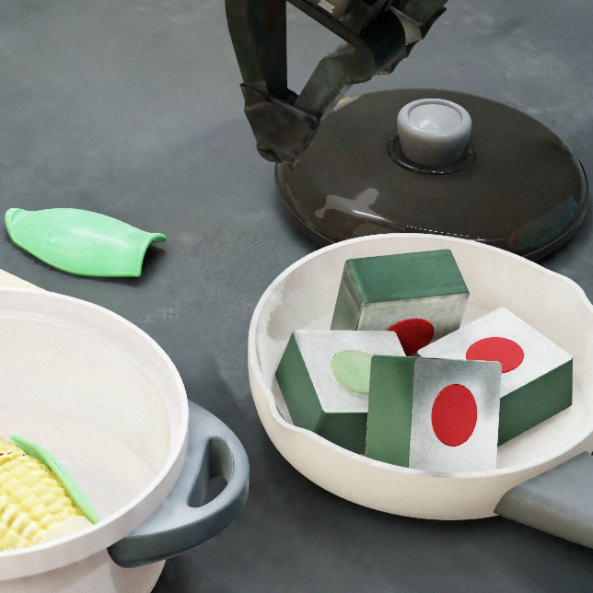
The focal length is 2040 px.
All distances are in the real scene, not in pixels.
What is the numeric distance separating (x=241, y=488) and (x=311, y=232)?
7.34 inches

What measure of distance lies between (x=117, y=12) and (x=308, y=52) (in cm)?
8.5

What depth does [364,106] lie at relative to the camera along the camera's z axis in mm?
776

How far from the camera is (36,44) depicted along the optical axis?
83.7 centimetres

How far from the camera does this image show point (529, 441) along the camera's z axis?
2.122 feet

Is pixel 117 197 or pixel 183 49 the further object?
pixel 183 49

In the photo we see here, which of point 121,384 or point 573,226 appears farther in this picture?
point 573,226

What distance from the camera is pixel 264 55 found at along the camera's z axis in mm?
616

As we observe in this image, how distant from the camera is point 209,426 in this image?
576mm

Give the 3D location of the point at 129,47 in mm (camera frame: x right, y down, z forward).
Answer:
(-68, -102, 838)

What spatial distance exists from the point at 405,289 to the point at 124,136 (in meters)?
0.182

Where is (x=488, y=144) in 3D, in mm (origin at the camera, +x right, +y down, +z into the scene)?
(71, -56, 756)

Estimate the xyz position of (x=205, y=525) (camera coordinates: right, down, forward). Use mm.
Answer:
(-24, 62, 549)

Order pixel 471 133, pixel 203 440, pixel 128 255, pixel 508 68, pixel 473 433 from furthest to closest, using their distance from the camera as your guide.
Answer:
pixel 508 68 → pixel 471 133 → pixel 128 255 → pixel 473 433 → pixel 203 440

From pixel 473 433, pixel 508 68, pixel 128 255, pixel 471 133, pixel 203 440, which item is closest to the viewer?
pixel 203 440

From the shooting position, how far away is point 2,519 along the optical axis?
56.4cm

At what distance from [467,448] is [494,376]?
0.024 meters

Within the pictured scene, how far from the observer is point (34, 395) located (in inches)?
24.74

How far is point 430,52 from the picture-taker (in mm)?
845

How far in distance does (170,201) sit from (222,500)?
22.0 centimetres

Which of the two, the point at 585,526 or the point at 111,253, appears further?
the point at 111,253

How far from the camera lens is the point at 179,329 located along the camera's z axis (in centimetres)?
69.1
